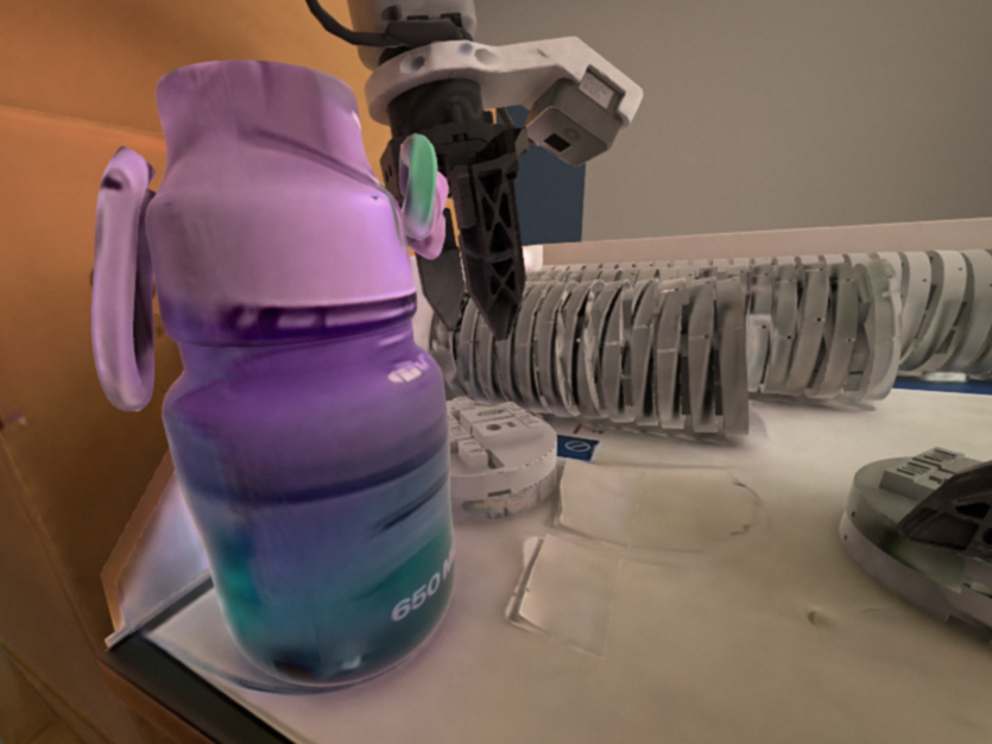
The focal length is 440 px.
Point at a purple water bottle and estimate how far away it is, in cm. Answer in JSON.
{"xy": [362, 441], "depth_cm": 11.5}
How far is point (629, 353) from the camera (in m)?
0.294
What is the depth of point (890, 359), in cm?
30.0
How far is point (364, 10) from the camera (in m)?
0.201
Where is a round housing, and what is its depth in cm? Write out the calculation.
Position in the image: (877, 317)
Edges: (869, 400), (880, 259)
Size in pixels = √((880 - 869)² + (400 - 259)²) = 141 px
Physical size ≈ 10.1 cm
Depth = focal length × physical size / size in pixels = 440 × 10.1 / 141 = 31.5 cm
